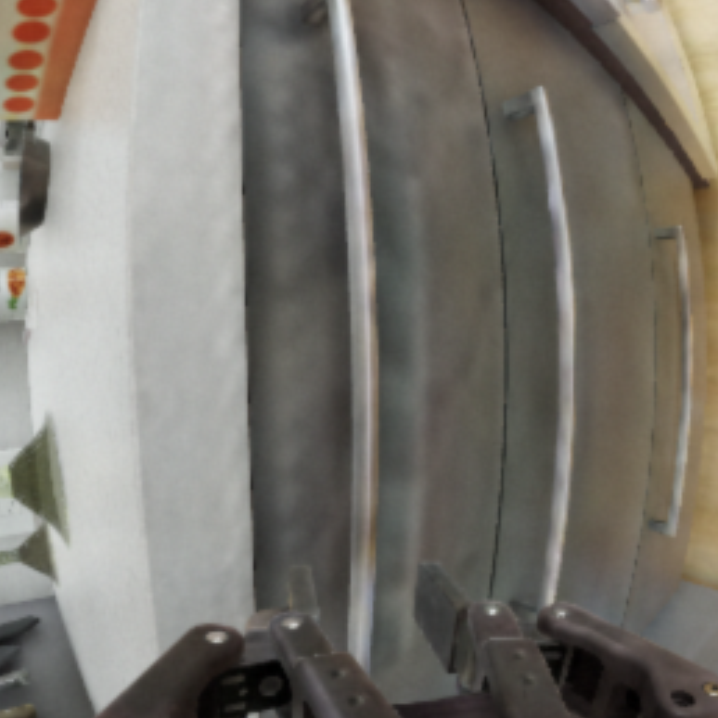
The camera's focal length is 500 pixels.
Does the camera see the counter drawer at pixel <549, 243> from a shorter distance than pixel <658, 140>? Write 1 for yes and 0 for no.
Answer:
1
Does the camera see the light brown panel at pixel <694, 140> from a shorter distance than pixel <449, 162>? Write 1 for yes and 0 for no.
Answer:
0
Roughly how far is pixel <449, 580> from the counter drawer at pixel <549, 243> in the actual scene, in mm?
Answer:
Best guess: 255 millimeters.
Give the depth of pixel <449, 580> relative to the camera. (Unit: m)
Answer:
That's 0.140 meters.
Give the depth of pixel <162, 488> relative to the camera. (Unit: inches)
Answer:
Roughly 5.3 inches.
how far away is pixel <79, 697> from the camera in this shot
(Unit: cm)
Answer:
The camera is 36.9 centimeters from pixel <79, 697>.
